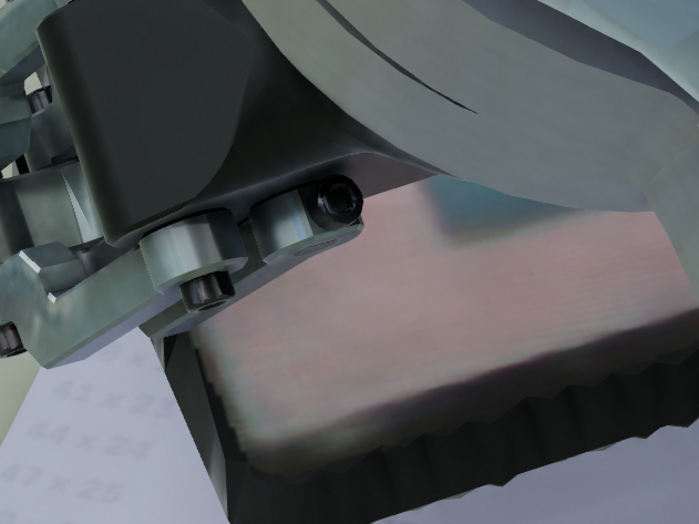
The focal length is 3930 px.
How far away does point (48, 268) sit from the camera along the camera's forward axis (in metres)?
0.424

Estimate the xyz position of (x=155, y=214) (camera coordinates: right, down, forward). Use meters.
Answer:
(-0.019, -0.005, 0.392)

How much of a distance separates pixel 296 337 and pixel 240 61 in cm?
9.9

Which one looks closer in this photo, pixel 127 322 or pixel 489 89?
pixel 489 89

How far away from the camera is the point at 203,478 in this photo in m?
0.565

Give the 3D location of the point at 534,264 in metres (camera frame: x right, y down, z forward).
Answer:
(0.023, 0.000, 0.482)

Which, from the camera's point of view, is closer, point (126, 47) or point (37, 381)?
point (126, 47)

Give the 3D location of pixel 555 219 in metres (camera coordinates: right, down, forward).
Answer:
(0.026, -0.005, 0.488)

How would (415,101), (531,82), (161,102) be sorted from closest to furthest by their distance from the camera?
1. (531,82)
2. (415,101)
3. (161,102)

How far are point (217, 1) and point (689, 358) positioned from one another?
10.3 cm

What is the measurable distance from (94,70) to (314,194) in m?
0.026

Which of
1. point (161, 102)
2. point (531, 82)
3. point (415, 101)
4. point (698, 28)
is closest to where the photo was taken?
point (698, 28)

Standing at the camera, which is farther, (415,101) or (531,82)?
(415,101)

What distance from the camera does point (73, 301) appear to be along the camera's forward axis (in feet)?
1.371

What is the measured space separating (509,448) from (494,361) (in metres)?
0.012

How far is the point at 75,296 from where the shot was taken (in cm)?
41.7

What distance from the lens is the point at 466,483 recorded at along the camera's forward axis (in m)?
0.465

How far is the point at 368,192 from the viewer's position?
423 millimetres

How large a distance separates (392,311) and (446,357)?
1.1 centimetres

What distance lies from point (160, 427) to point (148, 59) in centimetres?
18.9

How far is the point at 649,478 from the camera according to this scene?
1.799 ft

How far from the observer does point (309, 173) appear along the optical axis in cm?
39.6

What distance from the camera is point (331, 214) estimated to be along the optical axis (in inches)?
15.65
